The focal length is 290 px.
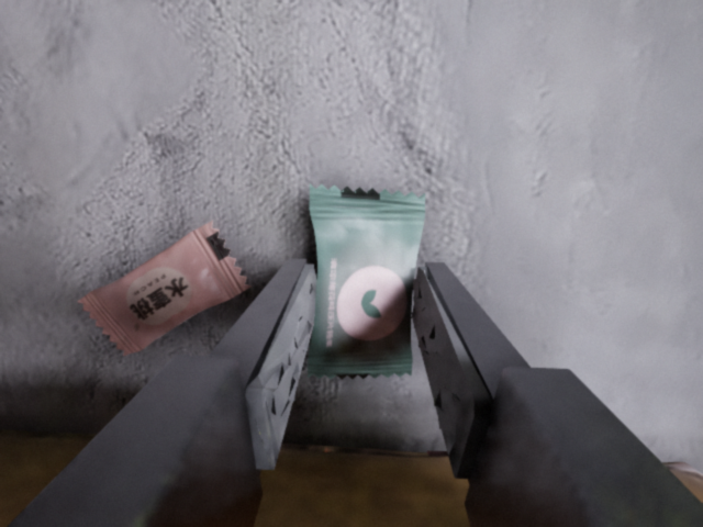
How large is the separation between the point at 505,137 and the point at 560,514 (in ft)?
0.264

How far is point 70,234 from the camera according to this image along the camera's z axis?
0.088m

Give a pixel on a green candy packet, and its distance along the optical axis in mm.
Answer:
[354, 268], 68 mm

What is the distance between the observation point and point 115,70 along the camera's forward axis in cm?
7.8

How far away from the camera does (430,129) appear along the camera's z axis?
0.249 ft

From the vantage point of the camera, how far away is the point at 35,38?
78mm

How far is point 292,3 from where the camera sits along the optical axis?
0.074 metres

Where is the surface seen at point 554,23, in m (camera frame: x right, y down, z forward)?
(0.050, -0.060, 0.072)

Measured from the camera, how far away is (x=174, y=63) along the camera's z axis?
7.7cm

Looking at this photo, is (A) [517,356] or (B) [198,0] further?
(B) [198,0]

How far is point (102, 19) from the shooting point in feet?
0.250

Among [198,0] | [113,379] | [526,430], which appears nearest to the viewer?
[526,430]

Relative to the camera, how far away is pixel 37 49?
78 millimetres

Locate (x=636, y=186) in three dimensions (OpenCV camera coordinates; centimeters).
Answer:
(7.7, -2.1, 7.8)

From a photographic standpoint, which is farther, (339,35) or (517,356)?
(339,35)

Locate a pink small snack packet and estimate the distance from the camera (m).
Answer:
[134, 324], 0.087 m

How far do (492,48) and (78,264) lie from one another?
133 mm

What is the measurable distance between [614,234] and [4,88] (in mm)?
175

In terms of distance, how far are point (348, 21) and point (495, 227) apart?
0.067 metres
